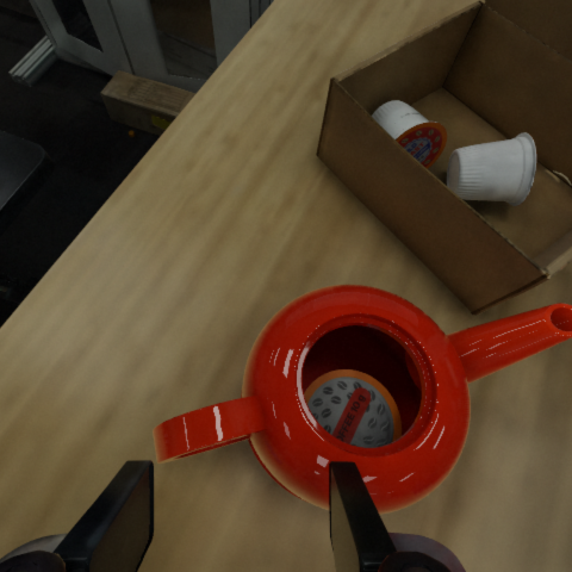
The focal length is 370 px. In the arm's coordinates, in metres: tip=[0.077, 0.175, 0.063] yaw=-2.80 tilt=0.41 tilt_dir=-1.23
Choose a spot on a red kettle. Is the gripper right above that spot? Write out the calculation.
Red kettle: pixel (336, 316)
Going straight down, the gripper lands at: (253, 470)
Offset right in the picture ~ 0.036 m
Offset up in the picture ~ 0.063 m
Picture right, in the arm's axes = (cos(yaw), sin(yaw)) = (cos(-2.80), sin(-2.80)) = (-0.942, -0.335)
Picture up, in the arm's axes = (-sin(yaw), cos(yaw)) = (0.335, -0.942)
Move = offset right * picture right + offset up * picture up = 0.036 * (-0.942, -0.335) + 0.063 * (0.335, -0.942) = (-0.013, -0.071) m
New position = tip + move = (0.077, 0.175) + (-0.013, -0.071) = (0.064, 0.104) m
Distance to move = sqrt((-0.013)**2 + (-0.071)**2) = 0.072 m
Lined up (within 0.02 m)? 0.072 >= 0.02, so no
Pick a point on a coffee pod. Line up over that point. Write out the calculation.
Coffee pod: pixel (484, 171)
Going straight down, the gripper lands at: (253, 470)
Offset right in the picture ~ 0.155 m
Offset up in the picture ~ 0.185 m
Picture right, in the arm's axes = (cos(yaw), sin(yaw)) = (cos(-2.80), sin(-2.80)) = (-0.942, -0.335)
Picture up, in the arm's axes = (-sin(yaw), cos(yaw)) = (0.335, -0.942)
Move = offset right * picture right + offset up * picture up = 0.155 * (-0.942, -0.335) + 0.185 * (0.335, -0.942) = (-0.084, -0.226) m
New position = tip + move = (0.077, 0.175) + (-0.084, -0.226) = (-0.007, -0.051) m
Distance to move = sqrt((-0.084)**2 + (-0.226)**2) = 0.241 m
Lined up already (within 0.02 m)? 0.241 >= 0.02, so no
